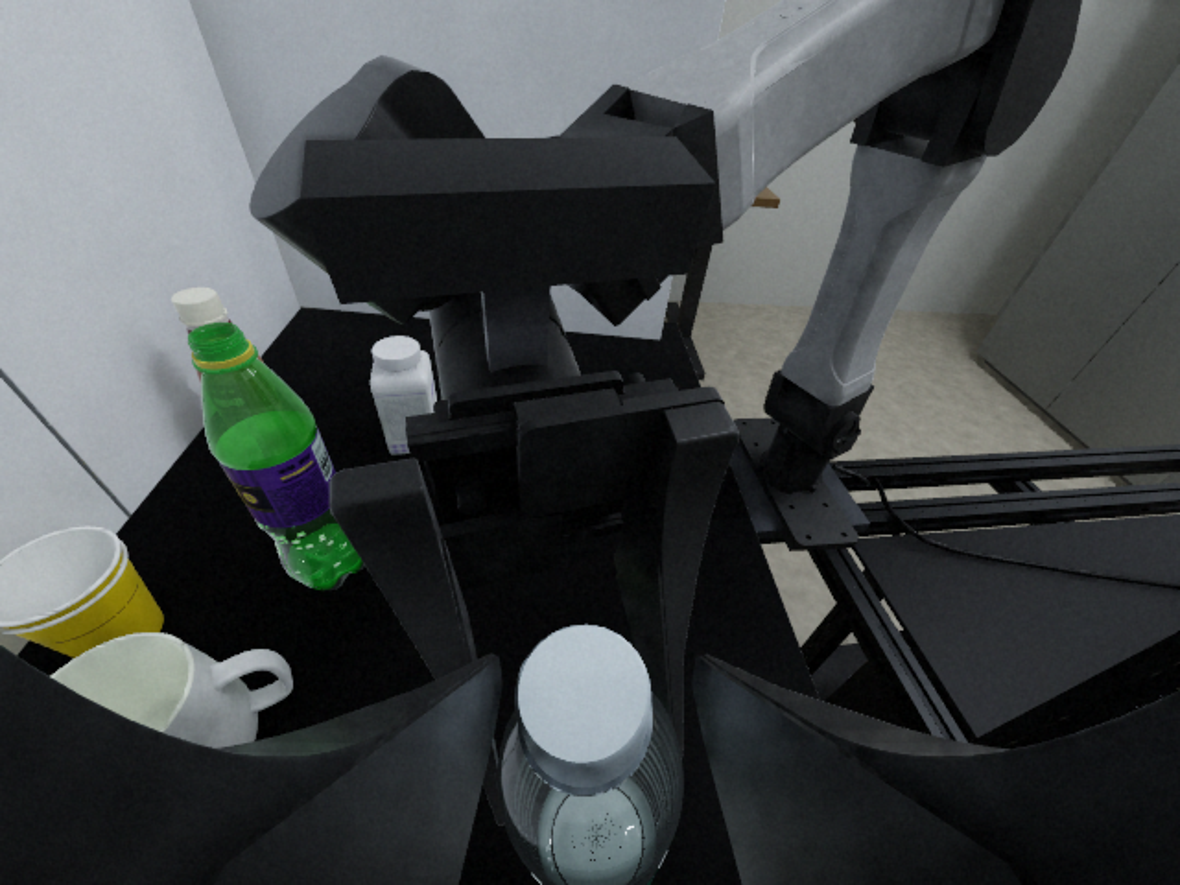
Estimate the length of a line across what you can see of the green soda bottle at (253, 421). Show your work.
True span ≈ 21.2 cm
Opposite edges: (195, 328), (349, 573)
Apparent span = sqrt((349 - 195)^2 + (573 - 328)^2) = 289 px
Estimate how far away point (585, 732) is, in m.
0.097
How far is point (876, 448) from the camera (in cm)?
178.4
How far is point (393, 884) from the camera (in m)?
0.061
